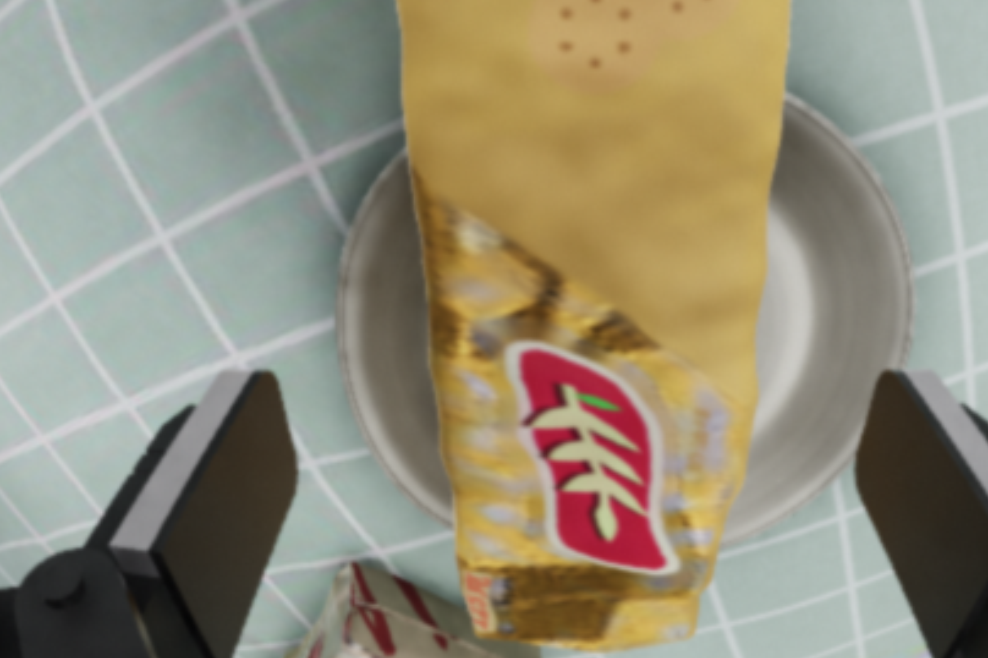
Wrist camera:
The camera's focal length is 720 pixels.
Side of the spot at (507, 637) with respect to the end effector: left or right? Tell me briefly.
Hmm, left.

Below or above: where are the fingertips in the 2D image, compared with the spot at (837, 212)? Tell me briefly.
In the 2D image, the fingertips are below the spot at (837, 212).

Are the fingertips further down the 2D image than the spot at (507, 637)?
No.

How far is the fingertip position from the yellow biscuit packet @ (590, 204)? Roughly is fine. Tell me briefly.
It measures 3 cm.

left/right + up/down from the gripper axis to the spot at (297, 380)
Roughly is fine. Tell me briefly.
Shift 7 cm to the left and 4 cm down.

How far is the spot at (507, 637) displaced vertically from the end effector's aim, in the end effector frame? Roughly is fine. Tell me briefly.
A correction of 8 cm down.

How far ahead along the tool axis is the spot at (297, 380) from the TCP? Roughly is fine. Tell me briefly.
7 cm ahead.

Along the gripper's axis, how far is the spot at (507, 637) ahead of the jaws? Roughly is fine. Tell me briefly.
About 2 cm.

